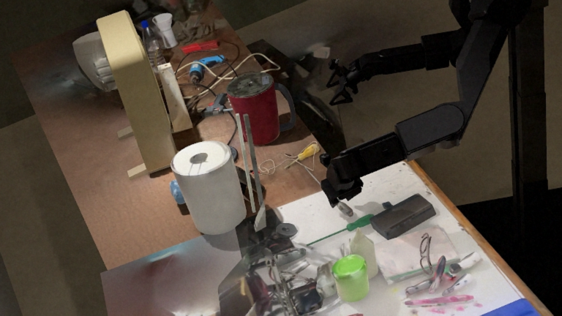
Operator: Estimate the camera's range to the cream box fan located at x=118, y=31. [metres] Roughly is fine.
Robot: Approximately 2.5 m.
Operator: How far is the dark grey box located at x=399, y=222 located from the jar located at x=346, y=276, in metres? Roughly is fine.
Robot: About 0.3 m.
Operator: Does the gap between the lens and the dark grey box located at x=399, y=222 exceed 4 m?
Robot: No.
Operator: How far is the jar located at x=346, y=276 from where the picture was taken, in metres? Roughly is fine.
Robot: It's about 1.8 m away.
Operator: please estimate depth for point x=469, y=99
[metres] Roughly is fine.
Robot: About 1.9 m from the camera.
